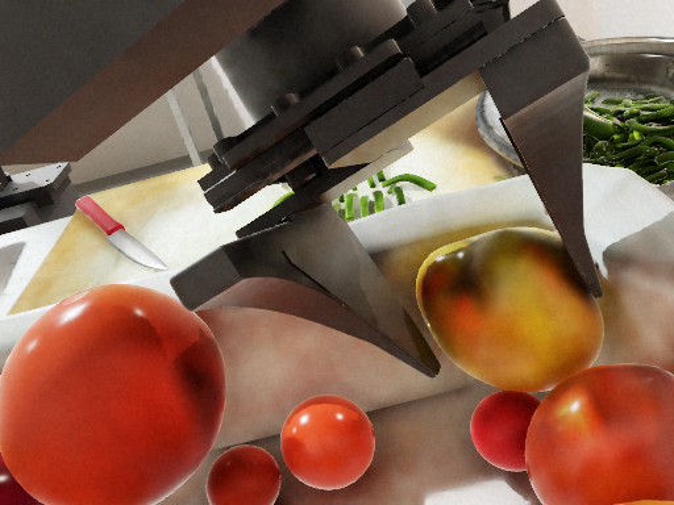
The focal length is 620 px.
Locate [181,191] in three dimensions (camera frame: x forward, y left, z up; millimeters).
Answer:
(599, 150, 59)

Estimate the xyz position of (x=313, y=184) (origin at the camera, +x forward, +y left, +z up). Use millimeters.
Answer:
(201, 7, 22)

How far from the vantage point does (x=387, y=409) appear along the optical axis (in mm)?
291

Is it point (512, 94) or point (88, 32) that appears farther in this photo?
point (512, 94)

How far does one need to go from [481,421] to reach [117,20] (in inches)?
7.65

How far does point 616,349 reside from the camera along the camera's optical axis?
0.241 m

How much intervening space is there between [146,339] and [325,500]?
10.5cm

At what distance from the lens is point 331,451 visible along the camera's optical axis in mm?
241

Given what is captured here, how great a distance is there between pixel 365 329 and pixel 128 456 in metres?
0.089

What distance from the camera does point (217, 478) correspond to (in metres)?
0.248

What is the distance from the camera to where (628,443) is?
0.620 feet

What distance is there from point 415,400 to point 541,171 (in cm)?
15.2

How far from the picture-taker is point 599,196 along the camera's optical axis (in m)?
0.246

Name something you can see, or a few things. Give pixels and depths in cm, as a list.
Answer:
- red handled knife (117,237): 53.6 cm

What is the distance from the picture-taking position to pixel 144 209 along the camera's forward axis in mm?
584

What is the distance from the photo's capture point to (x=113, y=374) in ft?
0.668

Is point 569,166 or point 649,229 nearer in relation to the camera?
point 569,166

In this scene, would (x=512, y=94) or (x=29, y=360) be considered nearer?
(x=512, y=94)
